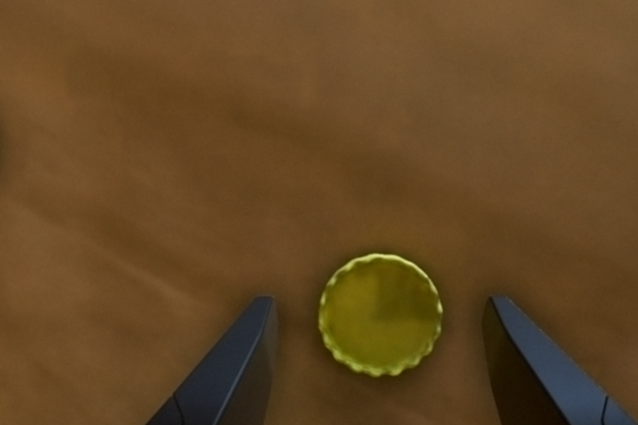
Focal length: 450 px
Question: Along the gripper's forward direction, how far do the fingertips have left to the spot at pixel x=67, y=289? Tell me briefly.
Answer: 1 cm in the pointing direction.

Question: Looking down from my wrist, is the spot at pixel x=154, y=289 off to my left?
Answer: Yep

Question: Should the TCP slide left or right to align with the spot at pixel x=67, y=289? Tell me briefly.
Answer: Confirmed: left.

